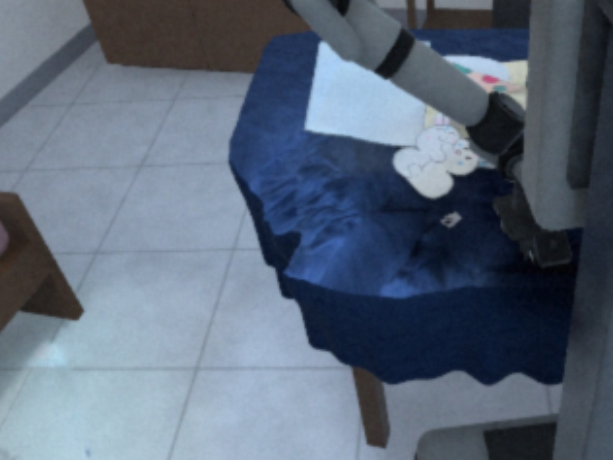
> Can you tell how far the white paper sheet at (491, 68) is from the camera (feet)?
4.7 feet.
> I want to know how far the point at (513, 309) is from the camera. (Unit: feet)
3.5 feet.
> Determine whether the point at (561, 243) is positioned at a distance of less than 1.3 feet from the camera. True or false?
False.
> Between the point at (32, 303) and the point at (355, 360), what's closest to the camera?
The point at (355, 360).
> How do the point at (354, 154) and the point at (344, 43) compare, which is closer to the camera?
The point at (344, 43).
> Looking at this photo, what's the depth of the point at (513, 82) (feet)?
4.6 feet.
